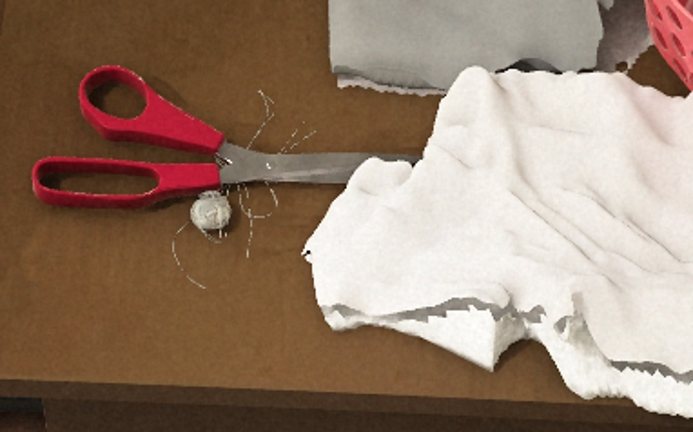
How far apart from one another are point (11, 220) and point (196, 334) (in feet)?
0.397

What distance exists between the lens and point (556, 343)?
1390 millimetres

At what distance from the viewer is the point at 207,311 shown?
1428mm

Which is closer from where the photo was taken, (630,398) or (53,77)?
(630,398)

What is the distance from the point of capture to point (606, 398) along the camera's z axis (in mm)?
1395

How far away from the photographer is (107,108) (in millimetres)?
1508

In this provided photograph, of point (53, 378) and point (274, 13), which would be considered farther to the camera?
point (274, 13)

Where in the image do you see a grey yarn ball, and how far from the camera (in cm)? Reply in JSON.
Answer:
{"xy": [204, 211], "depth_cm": 145.3}

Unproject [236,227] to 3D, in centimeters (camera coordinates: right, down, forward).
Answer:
(-5.6, 0.6, 145.9)

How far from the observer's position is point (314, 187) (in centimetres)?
147.5

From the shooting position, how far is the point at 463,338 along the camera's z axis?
1.404 metres

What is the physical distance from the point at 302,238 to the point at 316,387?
9.2 centimetres

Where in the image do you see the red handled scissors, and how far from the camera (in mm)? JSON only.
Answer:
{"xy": [196, 176], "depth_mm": 1464}

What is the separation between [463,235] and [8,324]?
9.20 inches

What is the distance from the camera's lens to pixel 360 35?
1523 millimetres

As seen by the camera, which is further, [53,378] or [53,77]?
[53,77]

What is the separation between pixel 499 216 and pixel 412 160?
0.220ft

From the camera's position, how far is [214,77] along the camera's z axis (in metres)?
1.520

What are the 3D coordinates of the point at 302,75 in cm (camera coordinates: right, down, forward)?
(-2.4, -7.5, 152.0)
